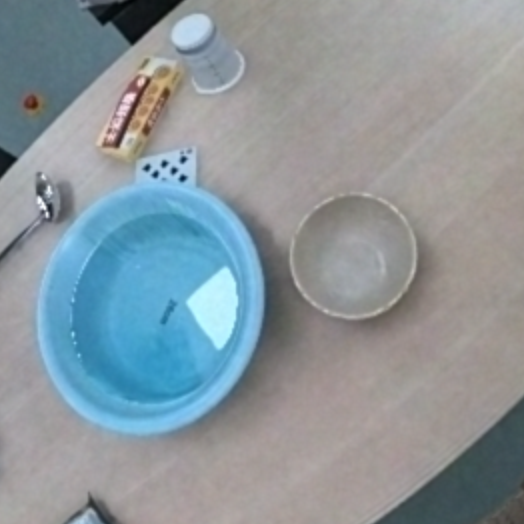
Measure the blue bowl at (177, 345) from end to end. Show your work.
Real span ≈ 25.5 cm
Opposite edges: (151, 182), (151, 433)
Apparent span = 433 - 182 = 251 px
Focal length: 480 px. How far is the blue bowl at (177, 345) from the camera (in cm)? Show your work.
Distance = focal length × real span / apparent span = 480 × 25.5 / 251 = 48.8 cm
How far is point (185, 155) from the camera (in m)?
0.591
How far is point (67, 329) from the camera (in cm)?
52.1
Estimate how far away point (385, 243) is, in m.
0.455
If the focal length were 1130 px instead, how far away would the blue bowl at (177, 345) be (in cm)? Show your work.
Distance = focal length × real span / apparent span = 1130 × 25.5 / 251 = 114.8 cm
